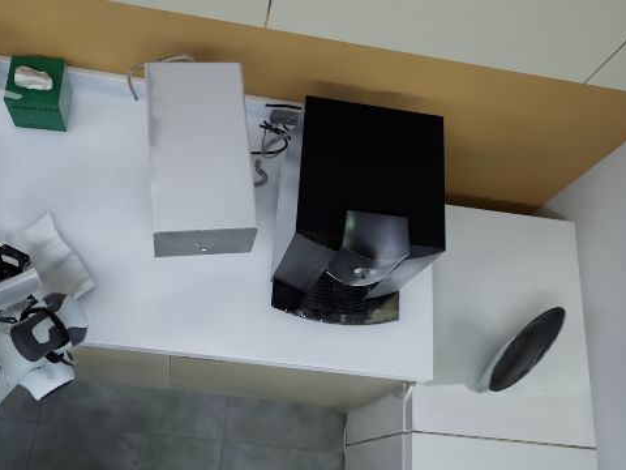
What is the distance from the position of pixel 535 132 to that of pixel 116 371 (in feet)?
4.122

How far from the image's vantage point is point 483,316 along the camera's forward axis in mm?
1658

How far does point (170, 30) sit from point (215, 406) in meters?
1.283

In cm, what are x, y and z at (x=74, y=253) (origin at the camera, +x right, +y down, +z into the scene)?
(-51.2, 4.1, 136.7)

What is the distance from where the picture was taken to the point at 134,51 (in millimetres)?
1418

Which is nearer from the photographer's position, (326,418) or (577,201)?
(577,201)

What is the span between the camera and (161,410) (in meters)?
2.106

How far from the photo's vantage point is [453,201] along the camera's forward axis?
2.027m

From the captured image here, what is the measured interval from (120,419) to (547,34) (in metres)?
1.760

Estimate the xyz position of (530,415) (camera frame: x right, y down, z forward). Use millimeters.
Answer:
(526, 438, 1587)

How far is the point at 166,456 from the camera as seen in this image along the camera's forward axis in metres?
2.060

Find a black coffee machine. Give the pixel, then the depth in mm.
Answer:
(363, 196), 1205 mm

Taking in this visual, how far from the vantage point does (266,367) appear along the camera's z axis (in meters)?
1.516

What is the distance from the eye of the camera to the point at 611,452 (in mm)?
1547

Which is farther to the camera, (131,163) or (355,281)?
(131,163)

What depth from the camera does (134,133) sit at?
1.507m

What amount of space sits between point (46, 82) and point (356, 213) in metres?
0.741

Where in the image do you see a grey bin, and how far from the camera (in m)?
[500,375], 1.608 m

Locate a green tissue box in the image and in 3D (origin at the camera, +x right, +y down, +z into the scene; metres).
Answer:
(48, 89), at (-0.572, -0.315, 1.374)

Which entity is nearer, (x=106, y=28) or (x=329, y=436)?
(x=106, y=28)
